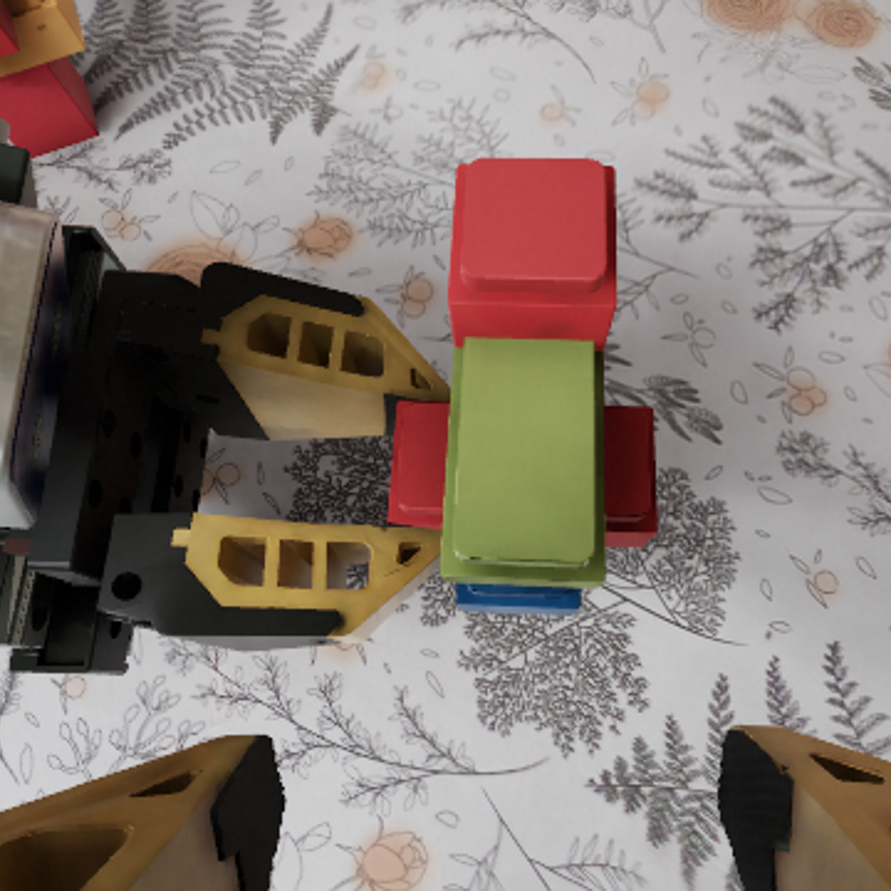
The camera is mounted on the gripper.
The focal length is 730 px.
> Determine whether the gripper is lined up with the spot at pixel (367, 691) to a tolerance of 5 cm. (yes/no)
no
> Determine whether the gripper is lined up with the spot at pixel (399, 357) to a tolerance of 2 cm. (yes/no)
no
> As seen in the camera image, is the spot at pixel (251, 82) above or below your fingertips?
The spot at pixel (251, 82) appears above the fingertips in the camera image.
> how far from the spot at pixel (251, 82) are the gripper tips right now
The gap is 12.4 in.
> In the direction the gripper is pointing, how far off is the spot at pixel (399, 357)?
Around 4.4 in forward.
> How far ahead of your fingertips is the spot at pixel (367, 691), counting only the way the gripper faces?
That'd be 4.7 in.
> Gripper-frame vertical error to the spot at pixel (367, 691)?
Move 3.5 in down.
